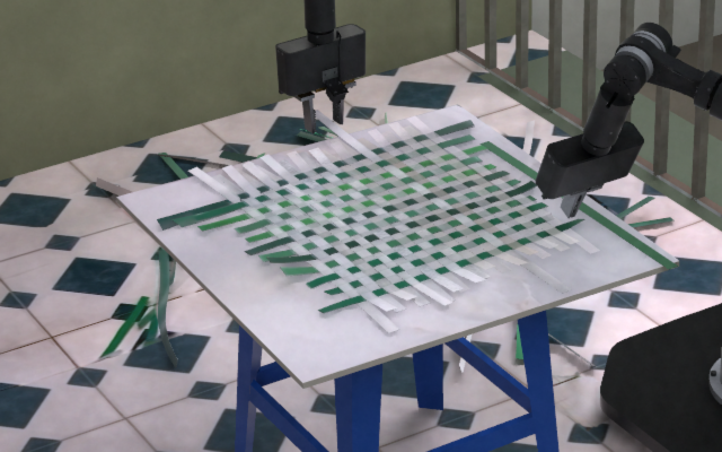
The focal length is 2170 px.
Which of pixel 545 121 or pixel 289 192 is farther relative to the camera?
pixel 545 121

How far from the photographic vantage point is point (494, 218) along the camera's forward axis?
3166 mm

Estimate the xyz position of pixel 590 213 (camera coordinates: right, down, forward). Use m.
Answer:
(0.336, -0.019, 3.174)

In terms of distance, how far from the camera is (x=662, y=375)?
11.710ft

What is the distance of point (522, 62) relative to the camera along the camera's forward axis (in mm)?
4608

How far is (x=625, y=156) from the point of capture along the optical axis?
10.000 feet

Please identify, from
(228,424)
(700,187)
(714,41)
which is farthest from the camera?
(714,41)

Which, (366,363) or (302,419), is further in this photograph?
(302,419)

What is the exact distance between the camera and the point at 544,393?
3.21m

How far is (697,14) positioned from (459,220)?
218.2cm

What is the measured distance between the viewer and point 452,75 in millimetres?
4723

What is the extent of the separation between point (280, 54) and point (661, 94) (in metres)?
1.10

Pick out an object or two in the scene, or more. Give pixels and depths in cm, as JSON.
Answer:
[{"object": "cut green strip", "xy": [163, 302], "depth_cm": 389.9}]

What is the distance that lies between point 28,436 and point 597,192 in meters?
1.28

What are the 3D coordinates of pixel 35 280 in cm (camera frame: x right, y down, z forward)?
(-60.1, 10.1, 400.3)

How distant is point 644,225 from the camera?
4.09 metres

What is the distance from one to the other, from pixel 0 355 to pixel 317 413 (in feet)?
1.95

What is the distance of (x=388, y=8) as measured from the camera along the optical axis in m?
4.69
